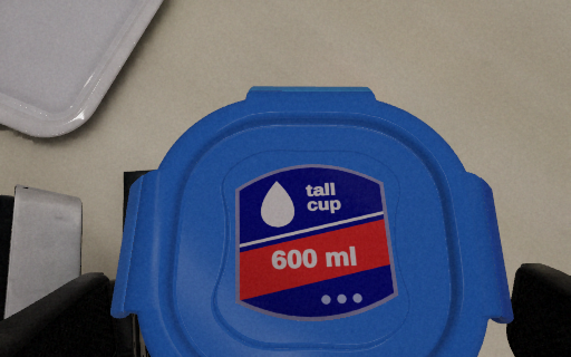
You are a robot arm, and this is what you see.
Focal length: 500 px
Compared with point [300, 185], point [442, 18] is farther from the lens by 0.22 meters.
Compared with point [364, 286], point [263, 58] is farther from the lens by 0.23 meters.
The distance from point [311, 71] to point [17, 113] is 0.19 meters.
